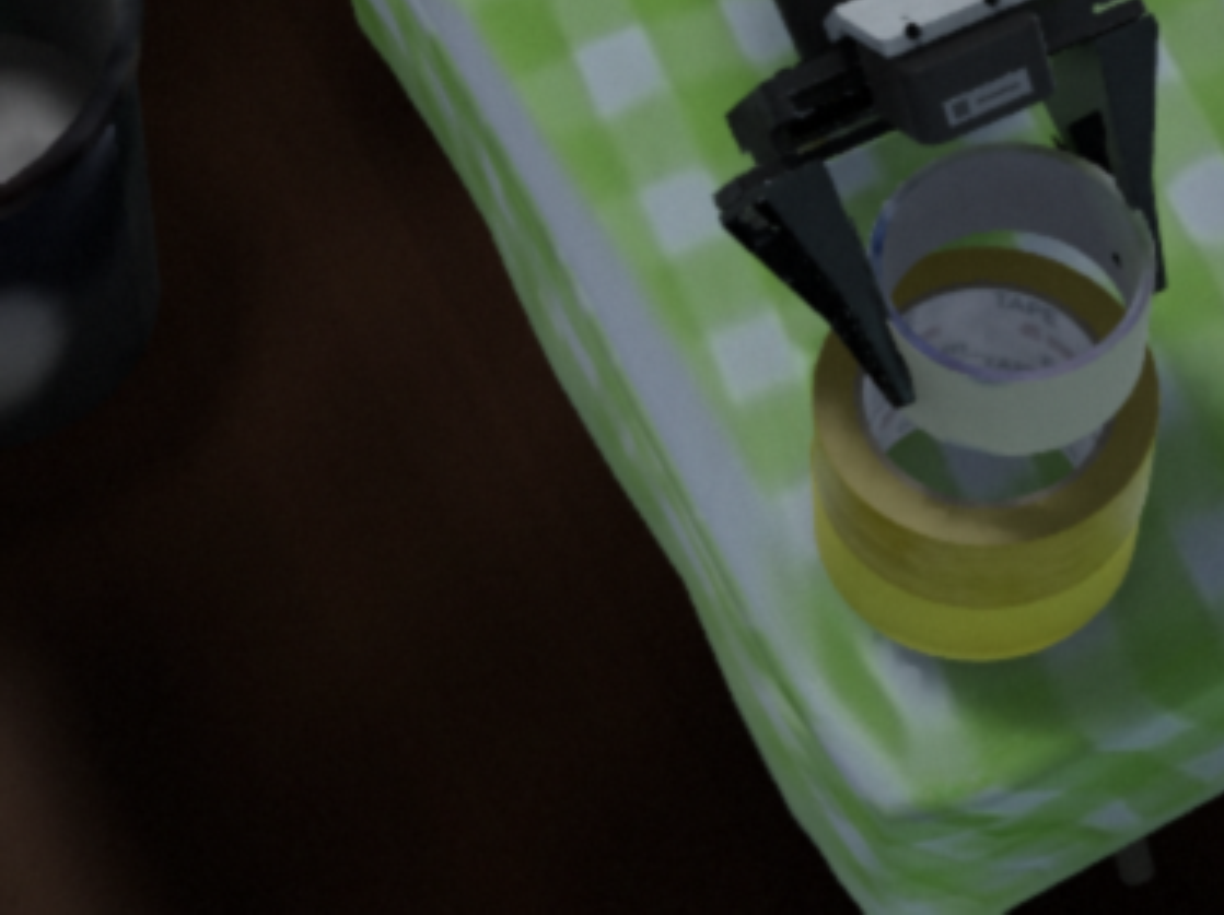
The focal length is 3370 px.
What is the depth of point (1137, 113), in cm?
98.6
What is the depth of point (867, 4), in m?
0.930
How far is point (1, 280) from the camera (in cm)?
160.2
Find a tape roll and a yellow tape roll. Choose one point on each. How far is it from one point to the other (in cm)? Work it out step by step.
Tape roll: at (1025, 427), depth: about 98.9 cm
Yellow tape roll: at (864, 493), depth: about 102.7 cm
Offset across the image: about 5.1 cm
Depth offset = 102.7 - 98.9 = 3.8 cm
Straight-line distance = sqrt(offset across the image^2 + depth offset^2) = sqrt(5.1^2 + 3.8^2) = 6.4 cm
